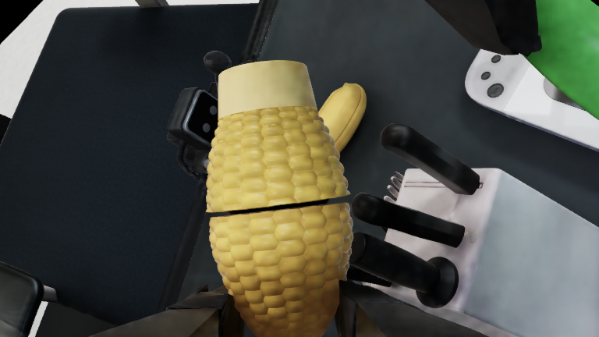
**How far into the scene is pixel 351,141, counting from the camera?**
The depth is 43.0 cm.

**Pixel 246,97: less than 20 cm from camera?**
yes

**Is pixel 157,125 nearer the camera than pixel 551,213, or is it the reverse?**
I'd say pixel 551,213.

**Checking: how far is the toy sharpening steel at 431,281 from my camera right now?**
22.9 cm.

**How far does the toy kitchen knife at 397,218 lie from the point of view of this shot?**
22.0 cm or so.

